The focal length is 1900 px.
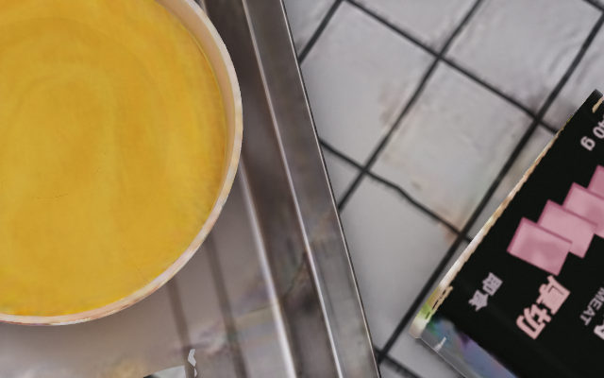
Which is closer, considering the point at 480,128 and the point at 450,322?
the point at 450,322

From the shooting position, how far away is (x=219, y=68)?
0.566 m

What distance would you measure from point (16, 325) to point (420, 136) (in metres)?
0.142

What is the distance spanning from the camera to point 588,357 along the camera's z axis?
0.552 m

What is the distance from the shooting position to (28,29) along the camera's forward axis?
1.867 ft

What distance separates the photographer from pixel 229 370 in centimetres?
59.0

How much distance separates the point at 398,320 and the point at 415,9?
0.104 metres

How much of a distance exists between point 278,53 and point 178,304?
0.085 meters

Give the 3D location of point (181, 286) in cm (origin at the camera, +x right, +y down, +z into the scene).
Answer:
(-3.8, 3.1, 59.7)

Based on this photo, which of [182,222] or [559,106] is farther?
[559,106]

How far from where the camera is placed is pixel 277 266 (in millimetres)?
599

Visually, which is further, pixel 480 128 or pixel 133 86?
pixel 480 128

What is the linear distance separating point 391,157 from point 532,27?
0.065 metres

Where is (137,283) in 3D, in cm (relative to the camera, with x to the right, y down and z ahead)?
(-4.7, 2.7, 54.5)

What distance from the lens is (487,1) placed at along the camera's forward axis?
62.6 centimetres

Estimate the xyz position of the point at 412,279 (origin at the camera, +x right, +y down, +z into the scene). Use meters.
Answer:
(0.035, 0.029, 0.602)

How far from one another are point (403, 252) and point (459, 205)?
0.94 inches

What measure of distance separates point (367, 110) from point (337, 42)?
0.025 metres

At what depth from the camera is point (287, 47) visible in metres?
0.604

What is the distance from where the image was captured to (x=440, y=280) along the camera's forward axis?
1.981 ft

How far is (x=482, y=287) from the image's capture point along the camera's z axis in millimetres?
556
